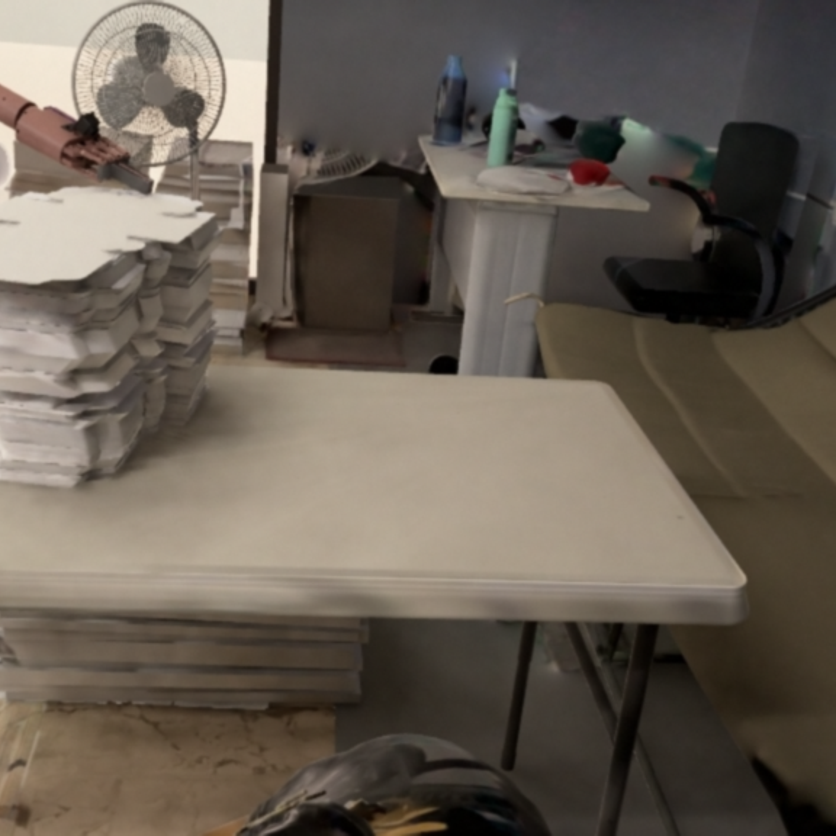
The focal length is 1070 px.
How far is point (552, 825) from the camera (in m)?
1.84
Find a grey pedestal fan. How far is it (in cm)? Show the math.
Position in the image: (122, 99)
Edge pixels: (71, 74), (221, 111)
Size in pixels = √((221 - 71)² + (111 - 74)²) = 154 px
Real size ≈ 42.2 cm
Depth = focal length × real size / size in pixels = 1070 × 42.2 / 154 = 293.2 cm
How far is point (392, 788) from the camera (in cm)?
125.2
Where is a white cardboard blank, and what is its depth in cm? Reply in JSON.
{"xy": [44, 244], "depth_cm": 121.3}
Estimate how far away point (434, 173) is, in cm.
329.7
